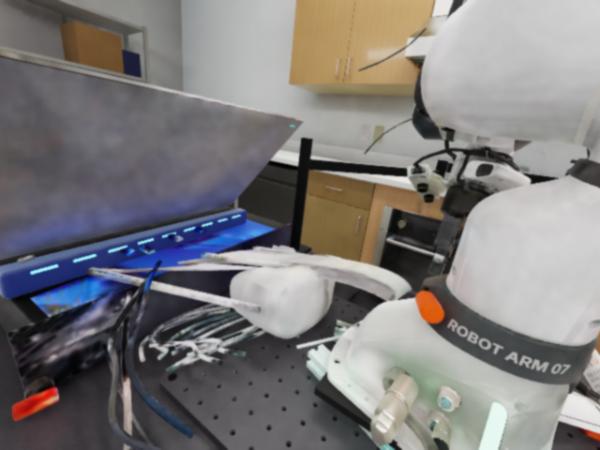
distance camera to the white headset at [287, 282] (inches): 14
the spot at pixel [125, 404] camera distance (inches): 10
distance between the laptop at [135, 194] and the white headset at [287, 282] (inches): 9
